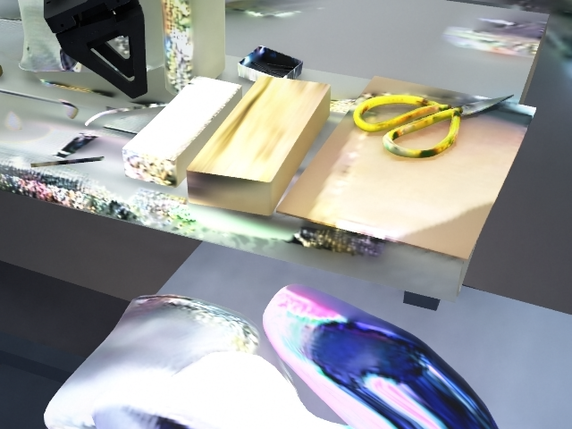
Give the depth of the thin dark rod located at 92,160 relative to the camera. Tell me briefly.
From the lens, the thin dark rod located at 92,160 is about 73.1 centimetres away.

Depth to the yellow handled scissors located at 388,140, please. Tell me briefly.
Along the camera's viewing axis, the yellow handled scissors located at 388,140 is 73.6 centimetres out.

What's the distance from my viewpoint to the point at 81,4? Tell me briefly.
Along the camera's viewing axis, the point at 81,4 is 59.9 centimetres out.

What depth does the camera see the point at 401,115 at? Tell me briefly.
From where the picture was taken, the point at 401,115 is about 77.4 centimetres away.

